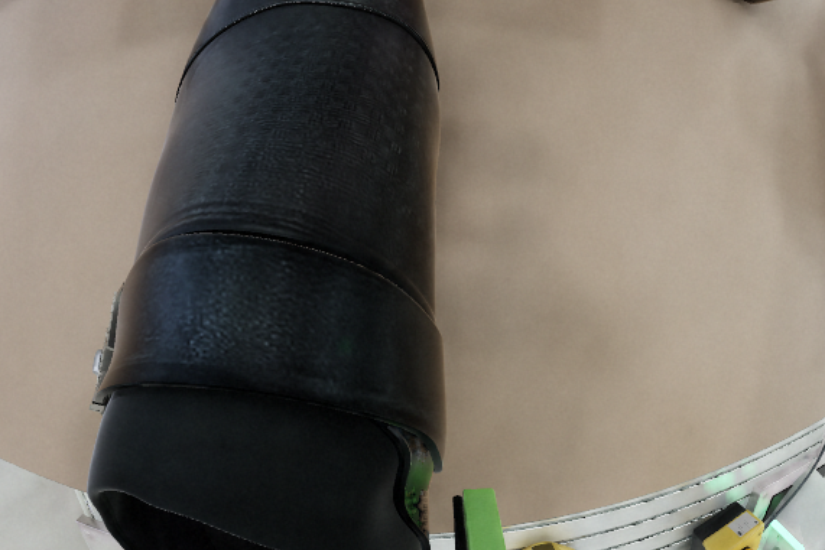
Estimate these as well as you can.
Prompt: Compute the displacement from the fingertips to the emergency stop button at (713,543) in the end-effector frame. Give it in cm.
Response: right 32.4, then down 27.3, then forward 14.9

Prompt: How much should the claw move across and up or down to aim at the spot at pixel (569,195)? Give it in cm.
Response: right 5.5, then up 7.9

Prompt: What two moves in the plane normal to the approach direction would put the TCP in line with the spot at pixel (519,16)? Give it in cm.
Response: right 3.8, then up 15.3

Prompt: Relative to the gripper, where exactly is the spot at pixel (460,250): left/right, above/below, ahead/behind? Give it in cm.
Response: right 1.3, then up 5.9, then forward 6.4

Prompt: How far ahead of your fingertips is the spot at pixel (519,16), counting only the way the gripper faces? Give it in cm. Digits only.
Response: 7.4

